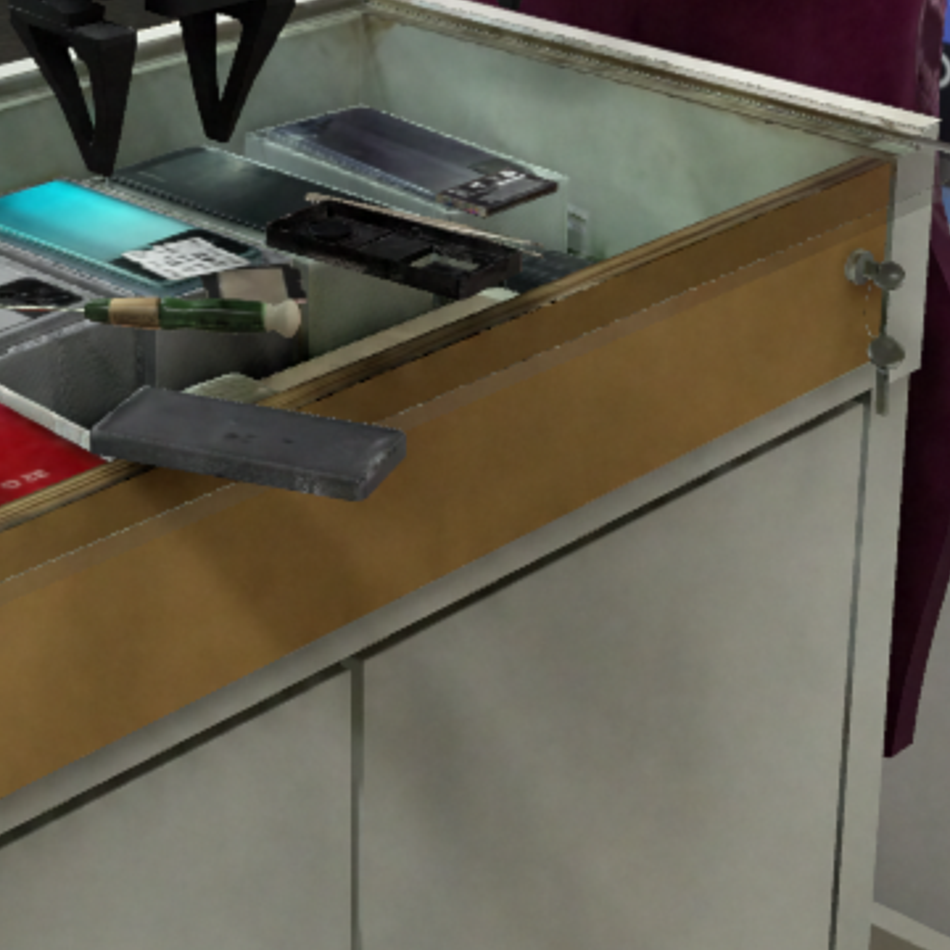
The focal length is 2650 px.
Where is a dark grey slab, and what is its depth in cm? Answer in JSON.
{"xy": [262, 447], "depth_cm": 98.3}
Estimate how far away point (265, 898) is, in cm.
113.6
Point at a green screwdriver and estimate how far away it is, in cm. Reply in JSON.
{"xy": [151, 315], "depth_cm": 110.5}
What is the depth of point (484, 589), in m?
1.216
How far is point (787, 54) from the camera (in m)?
1.537
